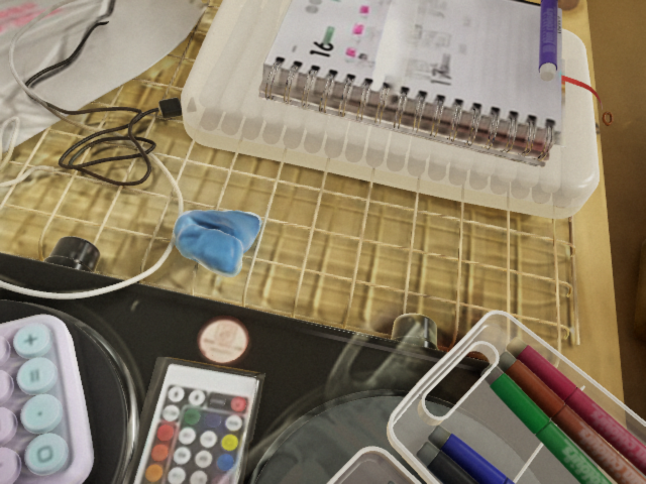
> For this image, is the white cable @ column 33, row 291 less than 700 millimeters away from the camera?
yes
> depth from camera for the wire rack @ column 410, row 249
That's 431 millimeters.
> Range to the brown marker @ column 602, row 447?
It's 313 millimeters away.
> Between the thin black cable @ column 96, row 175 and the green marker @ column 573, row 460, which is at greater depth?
I think the thin black cable.
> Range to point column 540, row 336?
Approximately 428 millimeters.
